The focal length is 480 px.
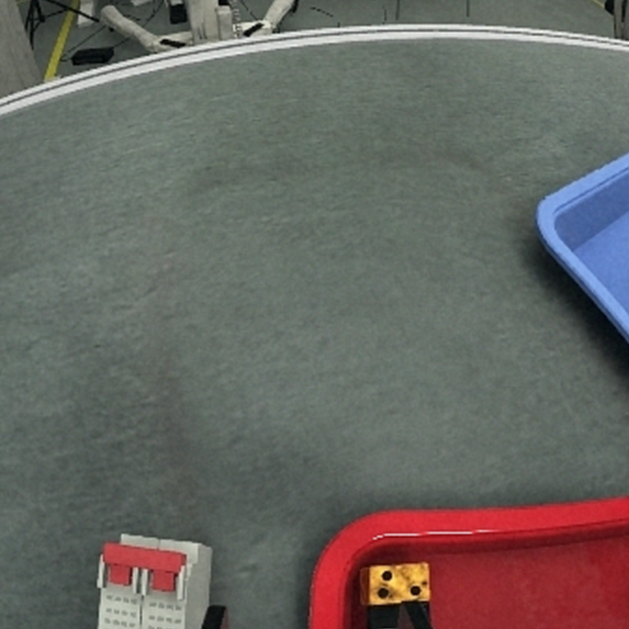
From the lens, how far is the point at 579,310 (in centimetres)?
31.8

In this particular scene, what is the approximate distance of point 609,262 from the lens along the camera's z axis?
1.119 feet

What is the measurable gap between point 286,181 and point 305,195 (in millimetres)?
21

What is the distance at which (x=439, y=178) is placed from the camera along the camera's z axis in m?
0.381

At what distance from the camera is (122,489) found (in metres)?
0.240

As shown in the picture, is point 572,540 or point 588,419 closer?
point 572,540

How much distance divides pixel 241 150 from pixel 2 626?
393mm

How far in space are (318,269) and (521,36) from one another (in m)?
0.529

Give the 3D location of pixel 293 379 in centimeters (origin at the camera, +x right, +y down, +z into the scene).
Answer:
(-1.2, 3.9, 28.1)

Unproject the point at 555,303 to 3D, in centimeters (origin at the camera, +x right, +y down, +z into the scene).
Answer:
(17.7, -0.9, 32.0)

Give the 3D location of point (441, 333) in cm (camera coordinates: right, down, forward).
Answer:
(8.2, 1.2, 30.3)

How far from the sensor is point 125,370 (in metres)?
0.279

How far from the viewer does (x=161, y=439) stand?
0.844ft

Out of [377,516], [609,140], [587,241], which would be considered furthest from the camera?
[609,140]

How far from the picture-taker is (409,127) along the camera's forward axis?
0.417 meters

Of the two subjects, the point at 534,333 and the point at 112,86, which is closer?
the point at 534,333

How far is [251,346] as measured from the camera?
0.292 metres

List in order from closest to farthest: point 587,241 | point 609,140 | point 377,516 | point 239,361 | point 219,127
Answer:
point 377,516, point 239,361, point 587,241, point 219,127, point 609,140

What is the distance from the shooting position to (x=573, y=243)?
34.3cm

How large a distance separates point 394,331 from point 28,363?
0.796 feet

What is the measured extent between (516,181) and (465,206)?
2.67 inches

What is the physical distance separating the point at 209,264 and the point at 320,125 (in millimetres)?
180

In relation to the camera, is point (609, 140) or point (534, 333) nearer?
point (534, 333)
